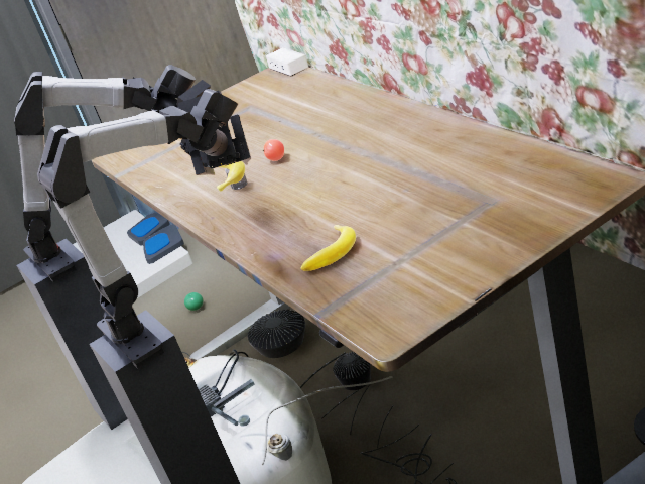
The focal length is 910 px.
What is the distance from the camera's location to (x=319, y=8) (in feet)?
8.685

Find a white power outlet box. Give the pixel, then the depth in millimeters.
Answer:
[283, 57], 2913 millimeters

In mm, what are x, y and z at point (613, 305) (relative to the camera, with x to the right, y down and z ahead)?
(925, 200, 2903)

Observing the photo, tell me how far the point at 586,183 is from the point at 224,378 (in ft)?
3.792

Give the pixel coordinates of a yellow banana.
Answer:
[346,245]

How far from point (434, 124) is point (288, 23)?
754 mm

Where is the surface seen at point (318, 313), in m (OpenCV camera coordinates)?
(-0.007, 0.141, 1.811)

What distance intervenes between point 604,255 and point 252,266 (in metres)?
1.574

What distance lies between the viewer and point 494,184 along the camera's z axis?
204.2 cm

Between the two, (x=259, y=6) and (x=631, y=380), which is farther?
(x=259, y=6)

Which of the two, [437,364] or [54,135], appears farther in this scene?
[437,364]

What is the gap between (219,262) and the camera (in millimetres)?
3740

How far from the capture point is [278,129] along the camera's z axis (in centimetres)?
258.3

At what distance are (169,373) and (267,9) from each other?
1.456 meters

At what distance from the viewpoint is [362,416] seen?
277.7cm

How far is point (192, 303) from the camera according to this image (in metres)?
3.457

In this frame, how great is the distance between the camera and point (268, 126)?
261.8cm

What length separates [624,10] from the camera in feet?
5.828

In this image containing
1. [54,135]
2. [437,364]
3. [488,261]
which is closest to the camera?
[54,135]
